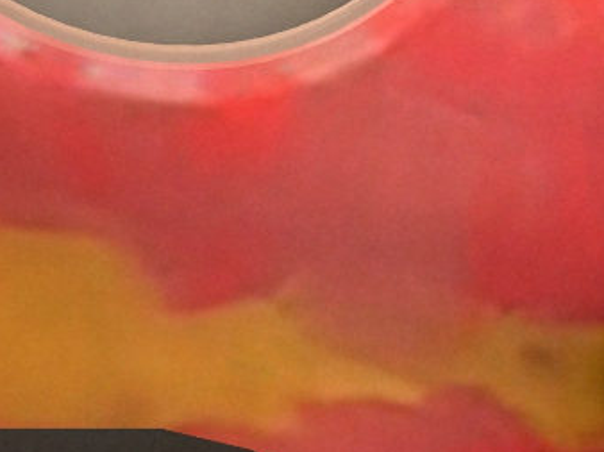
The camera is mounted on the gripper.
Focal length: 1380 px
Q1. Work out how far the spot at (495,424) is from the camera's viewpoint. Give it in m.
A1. 0.095

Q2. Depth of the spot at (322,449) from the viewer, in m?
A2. 0.092

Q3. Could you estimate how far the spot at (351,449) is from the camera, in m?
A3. 0.093

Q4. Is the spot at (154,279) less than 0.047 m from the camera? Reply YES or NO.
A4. NO

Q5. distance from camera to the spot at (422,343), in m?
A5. 0.095

